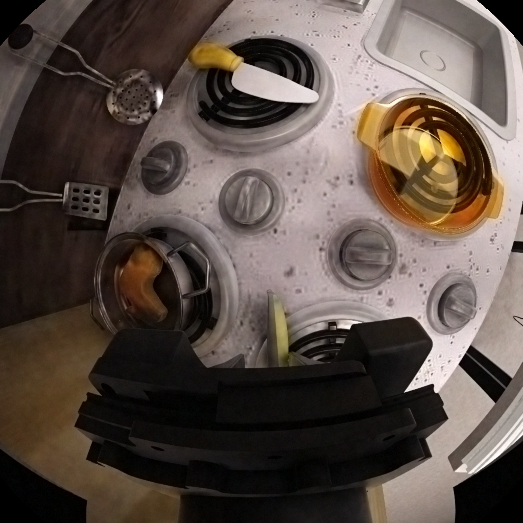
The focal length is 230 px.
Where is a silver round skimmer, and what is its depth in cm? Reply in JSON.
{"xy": [149, 104], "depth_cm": 16.2}
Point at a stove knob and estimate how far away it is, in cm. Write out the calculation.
Location: (253, 202)
Opposite edges: (231, 183), (265, 217)
Size in pixels = √((265 − 231)² + (217 − 183)²) = 48 px
Real size ≈ 3.7 cm
Depth = focal length × real size / size in pixels = 230 × 3.7 / 48 = 17.7 cm
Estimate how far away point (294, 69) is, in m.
0.143
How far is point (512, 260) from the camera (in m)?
0.562
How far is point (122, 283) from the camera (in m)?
0.174
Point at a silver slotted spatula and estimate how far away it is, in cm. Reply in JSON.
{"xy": [104, 195], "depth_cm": 16.9}
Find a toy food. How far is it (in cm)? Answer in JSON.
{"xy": [144, 267], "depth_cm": 16.1}
